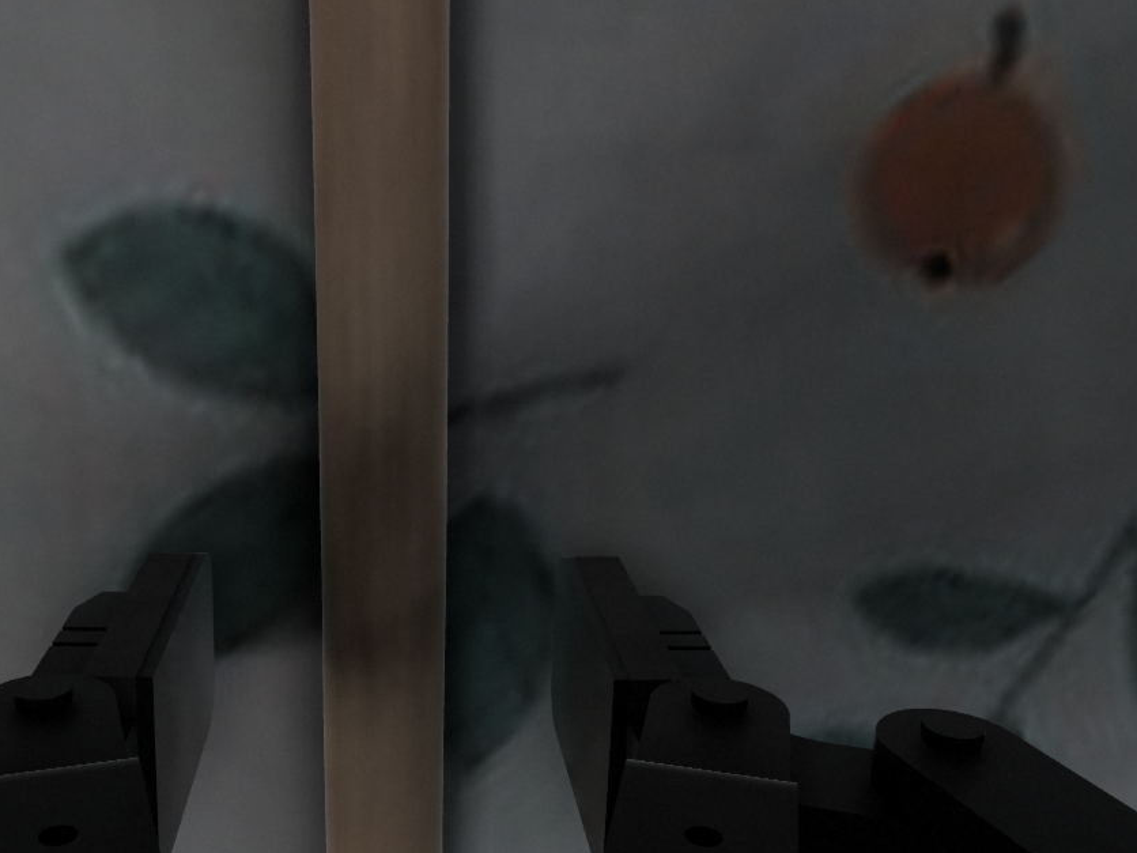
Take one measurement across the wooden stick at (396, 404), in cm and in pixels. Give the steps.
Real size ~ 1.5 cm
Opposite edges: (318, 404), (447, 404)
Size in the image = 447 - 318 = 129 px
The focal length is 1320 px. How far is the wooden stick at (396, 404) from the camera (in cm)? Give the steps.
Depth = focal length * real size / size in the image = 1320 * 1.5 / 129 = 15.3 cm
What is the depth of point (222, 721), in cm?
17.5
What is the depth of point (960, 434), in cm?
16.9
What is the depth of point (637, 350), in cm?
16.4
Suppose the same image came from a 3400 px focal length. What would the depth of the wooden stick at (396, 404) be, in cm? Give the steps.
Depth = focal length * real size / size in the image = 3400 * 1.5 / 129 = 39.5 cm
